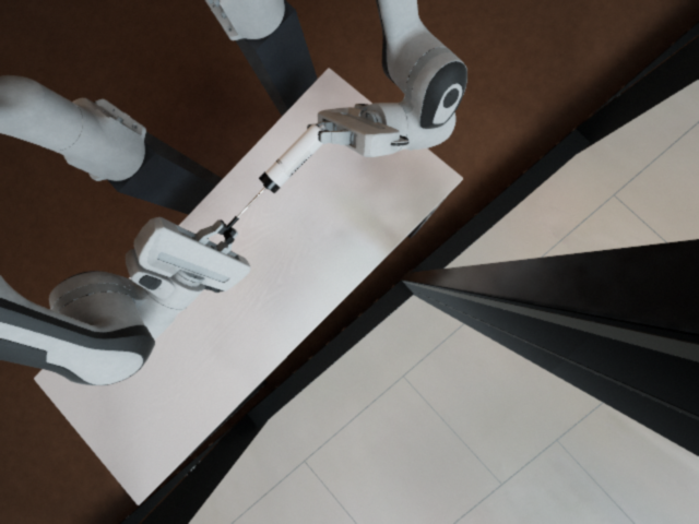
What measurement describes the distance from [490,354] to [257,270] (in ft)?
3.981

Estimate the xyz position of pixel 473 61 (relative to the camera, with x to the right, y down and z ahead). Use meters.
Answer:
(0.637, -1.030, 1.487)

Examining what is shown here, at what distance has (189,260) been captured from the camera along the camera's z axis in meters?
0.497

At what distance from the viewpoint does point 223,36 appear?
5.384 feet

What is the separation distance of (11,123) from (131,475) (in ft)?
2.794

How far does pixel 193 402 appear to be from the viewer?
2.500ft

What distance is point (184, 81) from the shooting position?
165.3 cm

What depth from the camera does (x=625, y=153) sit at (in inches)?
54.72

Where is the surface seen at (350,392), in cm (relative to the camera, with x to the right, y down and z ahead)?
(0.3, 66.4, 147.1)

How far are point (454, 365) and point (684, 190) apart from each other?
134.8 centimetres

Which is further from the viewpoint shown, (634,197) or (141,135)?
(634,197)

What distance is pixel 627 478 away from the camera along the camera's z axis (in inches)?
52.05

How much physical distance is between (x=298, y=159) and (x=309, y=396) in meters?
1.329

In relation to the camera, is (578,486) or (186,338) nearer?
(186,338)

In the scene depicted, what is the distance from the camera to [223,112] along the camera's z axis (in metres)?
1.619

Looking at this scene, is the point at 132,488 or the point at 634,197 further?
the point at 634,197

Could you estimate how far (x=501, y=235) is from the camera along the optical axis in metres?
1.431

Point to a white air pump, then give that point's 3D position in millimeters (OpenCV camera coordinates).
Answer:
(292, 158), at (-97, -175, 490)
